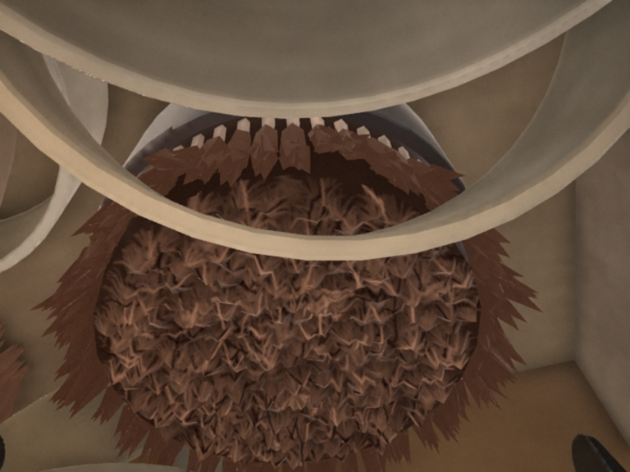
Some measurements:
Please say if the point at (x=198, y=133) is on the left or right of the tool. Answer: Left
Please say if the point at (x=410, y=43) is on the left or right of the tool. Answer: Right
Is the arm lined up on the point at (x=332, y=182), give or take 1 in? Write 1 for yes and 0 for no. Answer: 0
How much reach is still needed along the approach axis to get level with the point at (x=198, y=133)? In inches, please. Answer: 1.2 in
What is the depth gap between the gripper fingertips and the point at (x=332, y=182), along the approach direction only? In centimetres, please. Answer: 0.8 cm
